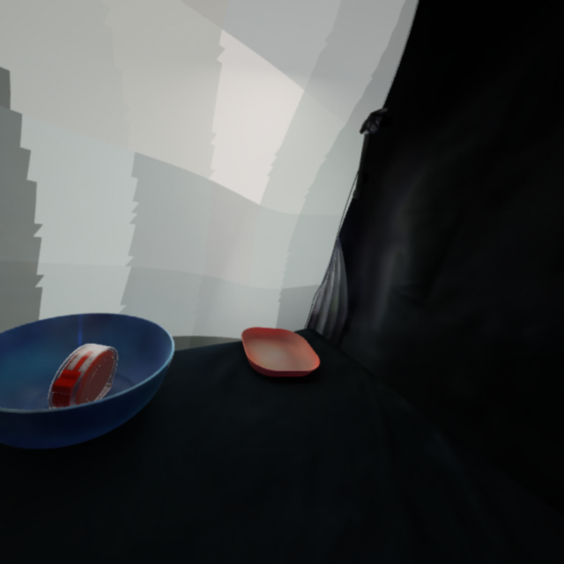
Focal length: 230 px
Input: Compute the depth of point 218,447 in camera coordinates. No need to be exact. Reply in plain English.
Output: Depth: 23 cm.
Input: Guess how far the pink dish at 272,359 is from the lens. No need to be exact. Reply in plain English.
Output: 40 cm.
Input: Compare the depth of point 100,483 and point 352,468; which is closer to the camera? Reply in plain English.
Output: Should be point 100,483.
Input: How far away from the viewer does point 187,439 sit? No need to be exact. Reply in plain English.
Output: Approximately 23 cm.
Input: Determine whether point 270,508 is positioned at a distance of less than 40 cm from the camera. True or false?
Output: True
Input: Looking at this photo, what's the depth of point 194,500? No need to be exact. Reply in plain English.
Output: 18 cm, roughly.
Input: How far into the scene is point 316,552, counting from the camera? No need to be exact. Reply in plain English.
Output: That's 17 cm.
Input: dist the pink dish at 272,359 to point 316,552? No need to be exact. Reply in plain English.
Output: My estimate is 24 cm.
